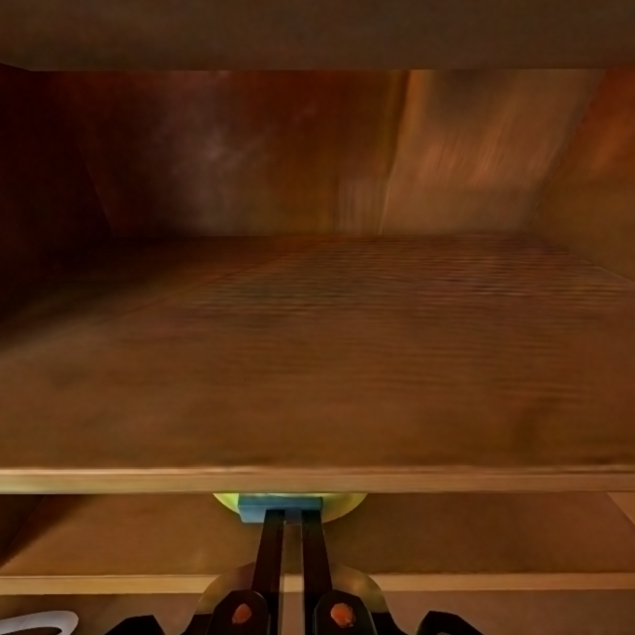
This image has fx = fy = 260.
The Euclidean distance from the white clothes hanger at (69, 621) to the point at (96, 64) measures 32.2 centimeters.
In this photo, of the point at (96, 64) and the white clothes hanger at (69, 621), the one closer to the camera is the point at (96, 64).
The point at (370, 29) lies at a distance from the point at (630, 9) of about 5.9 centimeters.
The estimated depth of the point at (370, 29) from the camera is 7.2 centimeters.
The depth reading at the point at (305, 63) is 10.3 centimeters.
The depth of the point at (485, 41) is 8.6 centimeters.
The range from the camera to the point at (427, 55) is 9.9 centimeters.
